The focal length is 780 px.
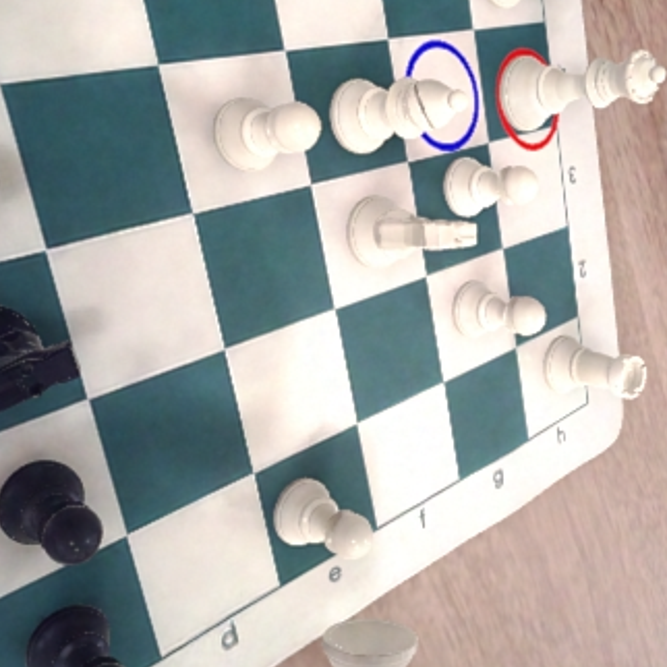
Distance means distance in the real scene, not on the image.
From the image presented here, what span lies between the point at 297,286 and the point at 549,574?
17.9 cm

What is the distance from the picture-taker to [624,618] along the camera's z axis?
362mm

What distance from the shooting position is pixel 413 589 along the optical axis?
278mm

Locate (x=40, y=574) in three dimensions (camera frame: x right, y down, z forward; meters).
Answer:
(-0.070, 0.058, 0.199)

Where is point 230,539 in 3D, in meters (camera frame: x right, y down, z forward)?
(-0.028, 0.059, 0.229)

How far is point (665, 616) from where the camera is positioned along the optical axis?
384mm

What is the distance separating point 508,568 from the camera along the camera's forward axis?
30.8cm

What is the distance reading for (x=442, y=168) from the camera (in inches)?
10.18

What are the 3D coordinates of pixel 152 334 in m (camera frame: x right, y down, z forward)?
(-0.046, 0.000, 0.207)

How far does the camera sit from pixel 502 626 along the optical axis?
0.310 m

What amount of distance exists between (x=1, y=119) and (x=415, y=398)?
0.150 m

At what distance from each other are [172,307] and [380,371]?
0.245ft

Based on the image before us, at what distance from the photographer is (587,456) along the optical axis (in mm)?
325

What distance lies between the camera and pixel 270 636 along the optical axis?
0.241m

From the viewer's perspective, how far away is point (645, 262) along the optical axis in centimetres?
33.9
